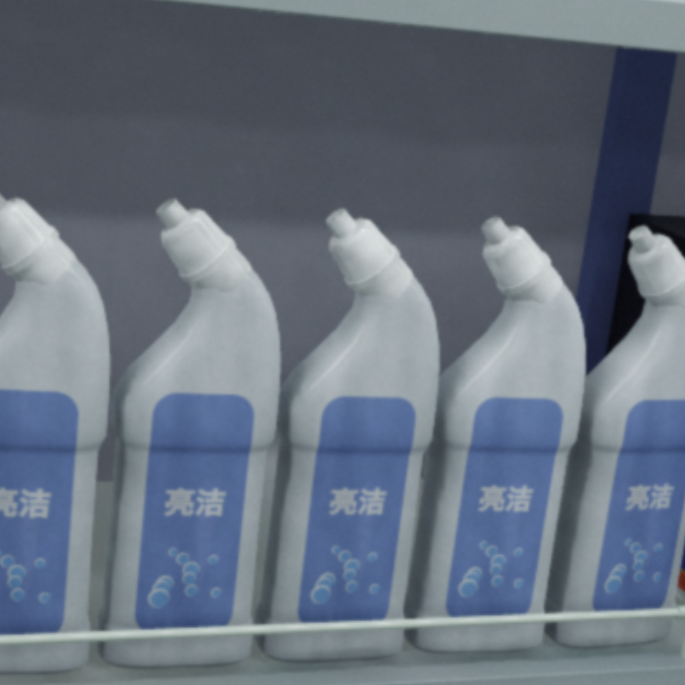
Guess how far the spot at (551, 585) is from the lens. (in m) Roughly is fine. 0.93
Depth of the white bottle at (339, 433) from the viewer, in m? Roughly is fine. 0.83
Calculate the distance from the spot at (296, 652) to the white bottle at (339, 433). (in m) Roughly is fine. 0.13
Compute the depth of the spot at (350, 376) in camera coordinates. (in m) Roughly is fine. 0.82
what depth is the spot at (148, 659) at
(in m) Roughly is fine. 0.83
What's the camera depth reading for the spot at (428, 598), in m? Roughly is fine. 0.88
